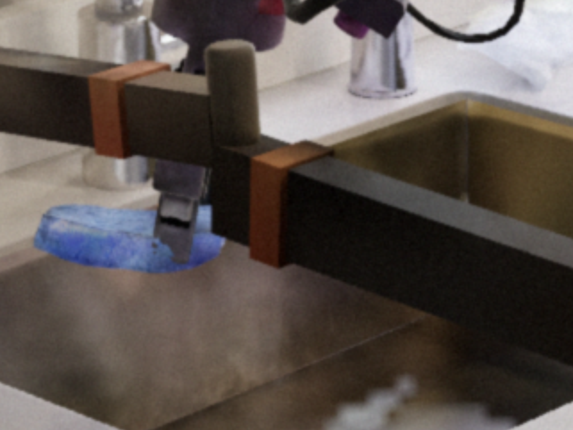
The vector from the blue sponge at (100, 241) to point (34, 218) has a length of 0.25 m.
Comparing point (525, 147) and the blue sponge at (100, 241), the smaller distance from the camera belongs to the blue sponge at (100, 241).
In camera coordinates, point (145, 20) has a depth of 2.13 m.
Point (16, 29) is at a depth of 2.17 m.
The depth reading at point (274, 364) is 2.26 m.
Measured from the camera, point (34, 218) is 2.11 m away.
